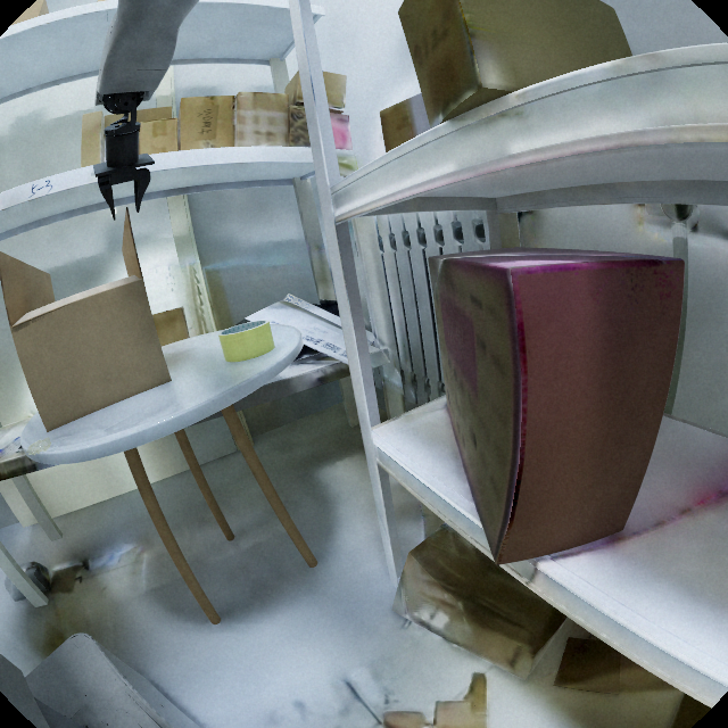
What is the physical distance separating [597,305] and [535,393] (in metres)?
0.07

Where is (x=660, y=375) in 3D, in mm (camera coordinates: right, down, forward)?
(217, 9, 180)

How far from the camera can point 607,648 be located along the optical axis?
36.5 centimetres

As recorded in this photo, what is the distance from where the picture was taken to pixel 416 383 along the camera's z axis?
47.59 inches

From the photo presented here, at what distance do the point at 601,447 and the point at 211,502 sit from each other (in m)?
0.91

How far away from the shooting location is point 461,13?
0.406 ft

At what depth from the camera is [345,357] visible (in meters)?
0.95

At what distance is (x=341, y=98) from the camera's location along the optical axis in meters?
0.77

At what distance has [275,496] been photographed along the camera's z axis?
68.6 cm

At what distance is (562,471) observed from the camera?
21.1cm

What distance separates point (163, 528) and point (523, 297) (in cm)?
69.7

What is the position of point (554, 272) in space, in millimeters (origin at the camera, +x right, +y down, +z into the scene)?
(107, -52, 165)

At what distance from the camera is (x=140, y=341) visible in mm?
425

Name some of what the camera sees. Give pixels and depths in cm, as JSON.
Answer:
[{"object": "large cardboard box", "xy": [573, 377], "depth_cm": 18.5}, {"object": "brown cardboard box", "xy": [105, 340], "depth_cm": 38.8}]

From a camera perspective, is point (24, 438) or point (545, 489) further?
point (24, 438)

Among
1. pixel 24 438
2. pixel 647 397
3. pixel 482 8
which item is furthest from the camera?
pixel 24 438

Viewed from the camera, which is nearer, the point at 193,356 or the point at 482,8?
the point at 482,8

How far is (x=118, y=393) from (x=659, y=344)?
62.3cm
